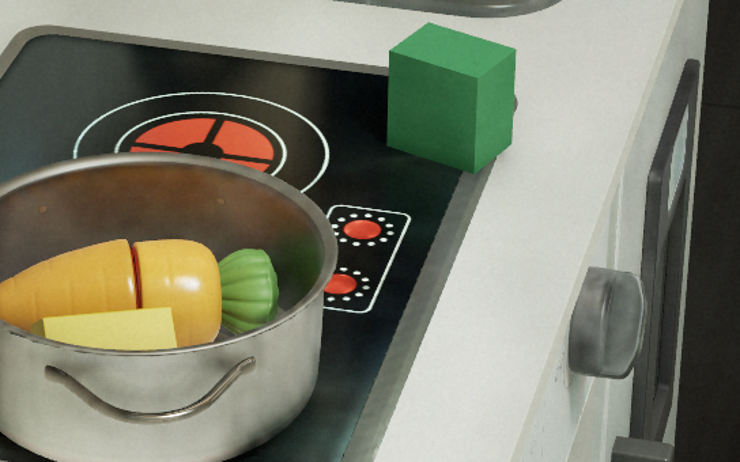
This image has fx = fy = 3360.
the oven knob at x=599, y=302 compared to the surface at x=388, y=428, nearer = The surface at x=388, y=428
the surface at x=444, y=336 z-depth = 110.9 cm
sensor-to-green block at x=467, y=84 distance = 117.9 cm
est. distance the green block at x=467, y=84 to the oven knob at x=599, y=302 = 10.2 cm
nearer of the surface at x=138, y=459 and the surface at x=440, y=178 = The surface at x=138, y=459
